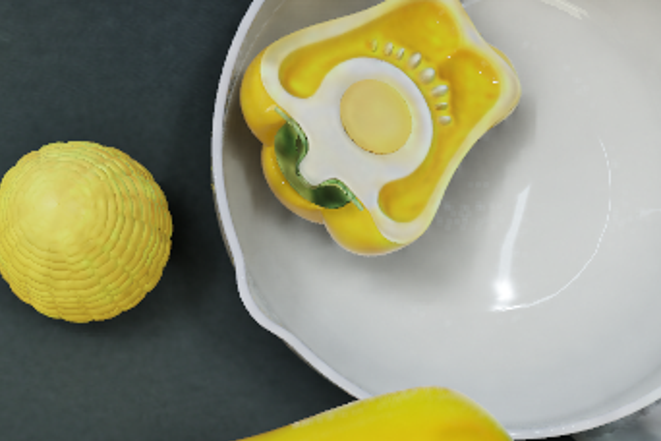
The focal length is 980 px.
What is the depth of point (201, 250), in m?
0.221
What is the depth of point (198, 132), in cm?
22.4
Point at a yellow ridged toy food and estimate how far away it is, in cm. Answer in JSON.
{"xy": [70, 198], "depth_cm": 18.2}
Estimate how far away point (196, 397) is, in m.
0.217
